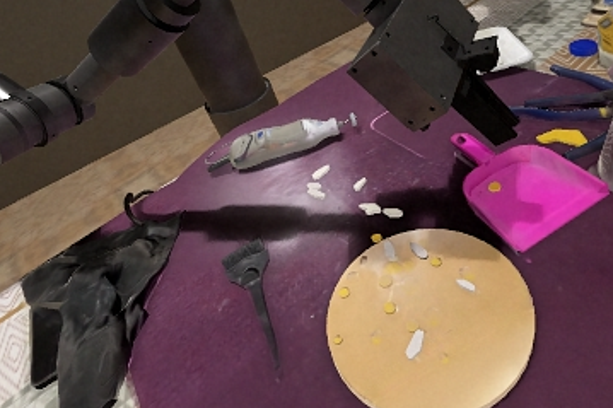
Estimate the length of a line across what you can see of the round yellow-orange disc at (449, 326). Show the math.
Physical size: about 20.5 cm
Edge pixels: (326, 326), (534, 326)
Size in pixels = 534 - 326 = 208 px
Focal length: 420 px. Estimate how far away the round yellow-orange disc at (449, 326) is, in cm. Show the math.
Distance from the camera = focal length * physical size / size in pixels = 420 * 20.5 / 208 = 41.4 cm
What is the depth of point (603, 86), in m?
0.636
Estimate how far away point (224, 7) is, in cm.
79.9
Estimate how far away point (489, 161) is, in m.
0.550
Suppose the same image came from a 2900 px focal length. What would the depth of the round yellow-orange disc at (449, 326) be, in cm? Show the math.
Distance from the camera = focal length * physical size / size in pixels = 2900 * 20.5 / 208 = 285.8 cm
